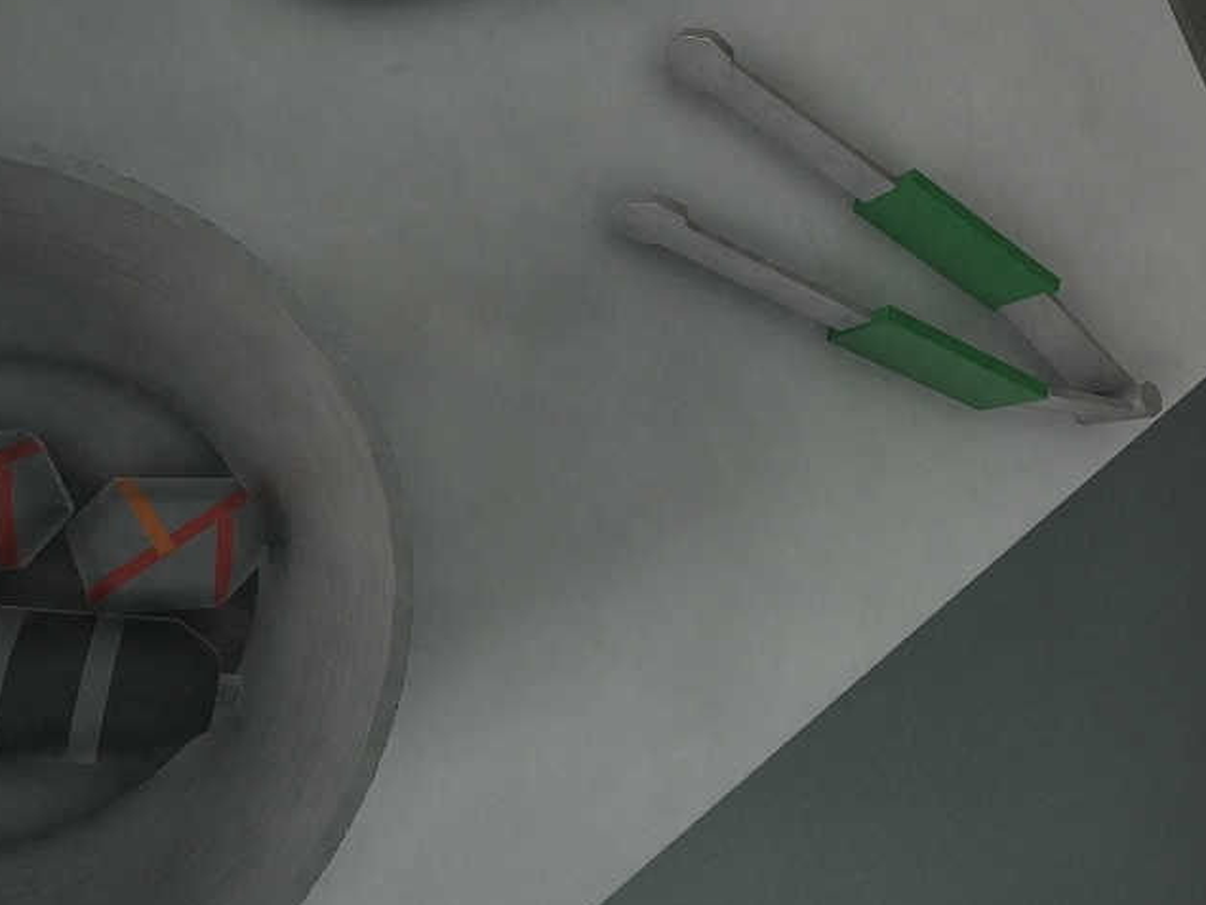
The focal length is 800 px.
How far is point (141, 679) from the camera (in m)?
0.124
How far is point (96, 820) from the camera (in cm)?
13.5
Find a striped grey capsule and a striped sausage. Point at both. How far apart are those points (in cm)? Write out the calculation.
Striped grey capsule: pixel (193, 521), depth ≈ 13.1 cm
Striped sausage: pixel (42, 683), depth ≈ 11.9 cm
Gap across the image ≈ 2.8 cm
Depth gap = 13.1 - 11.9 = 1.2 cm
Straight-line distance = √(gap across the image² + depth gap²) = √(2.8² + 1.2²) = 3.0 cm
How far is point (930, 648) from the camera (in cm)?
122.1
